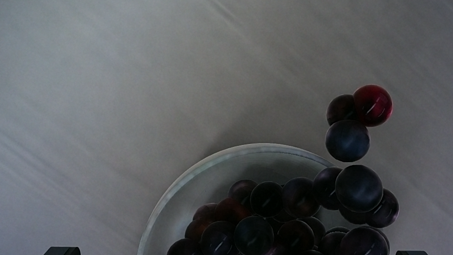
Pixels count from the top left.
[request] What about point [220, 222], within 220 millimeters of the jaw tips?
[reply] yes
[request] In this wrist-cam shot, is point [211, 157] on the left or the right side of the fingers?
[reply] left
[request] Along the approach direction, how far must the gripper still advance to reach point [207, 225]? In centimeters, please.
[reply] approximately 10.0 centimeters
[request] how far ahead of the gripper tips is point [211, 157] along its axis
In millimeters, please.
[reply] approximately 90 millimeters
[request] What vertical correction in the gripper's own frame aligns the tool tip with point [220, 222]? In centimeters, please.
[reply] down 1.9 centimeters
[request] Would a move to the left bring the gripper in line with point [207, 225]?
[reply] yes
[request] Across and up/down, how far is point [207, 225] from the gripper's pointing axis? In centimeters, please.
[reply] left 1.5 centimeters, down 2.4 centimeters
